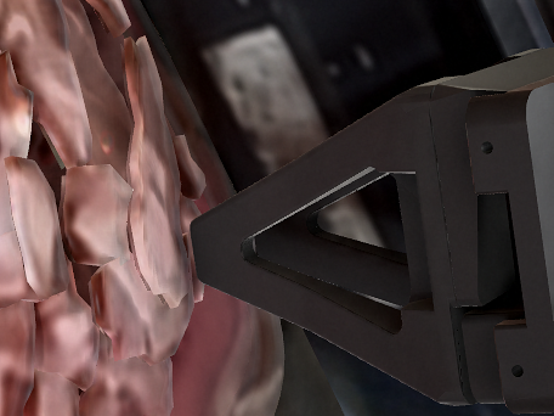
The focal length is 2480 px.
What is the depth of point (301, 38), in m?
0.60
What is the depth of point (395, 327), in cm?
53.3
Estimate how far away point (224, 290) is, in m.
0.56
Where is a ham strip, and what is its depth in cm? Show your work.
Pixel: (46, 236)
Endpoints: (24, 158), (49, 296)
Size in the image = √((49 - 24)² + (296 - 158)²) = 140 px
True size ≈ 3.0 cm
Depth = focal length · true size / size in the image = 2480 · 3.0 / 140 = 53.1 cm
